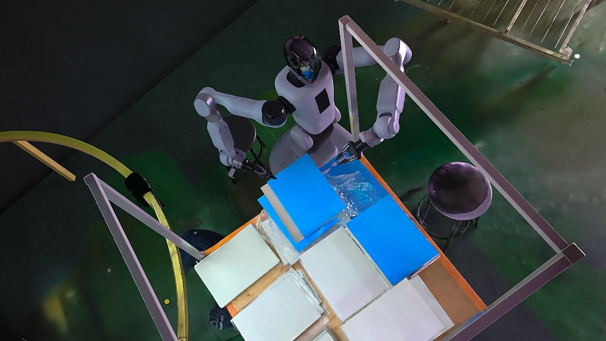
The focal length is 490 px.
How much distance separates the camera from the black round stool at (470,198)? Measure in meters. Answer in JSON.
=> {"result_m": 2.51}
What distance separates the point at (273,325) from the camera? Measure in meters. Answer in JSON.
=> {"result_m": 2.27}
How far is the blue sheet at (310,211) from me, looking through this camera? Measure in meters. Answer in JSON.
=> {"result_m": 2.39}
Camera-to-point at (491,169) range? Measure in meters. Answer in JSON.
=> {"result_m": 1.35}
